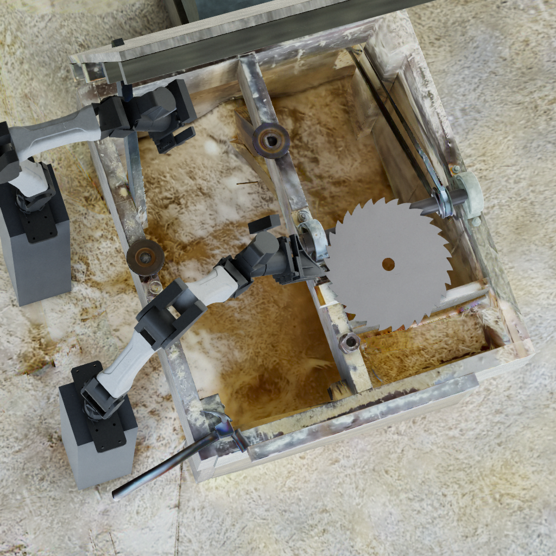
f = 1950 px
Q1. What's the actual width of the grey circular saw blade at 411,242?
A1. The real width of the grey circular saw blade at 411,242 is about 0.30 m.

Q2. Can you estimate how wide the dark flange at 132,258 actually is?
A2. The estimated width of the dark flange at 132,258 is 0.09 m.

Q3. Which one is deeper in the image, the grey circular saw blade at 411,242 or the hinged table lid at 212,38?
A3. Of the hinged table lid at 212,38 and the grey circular saw blade at 411,242, the one sitting further away is the grey circular saw blade.

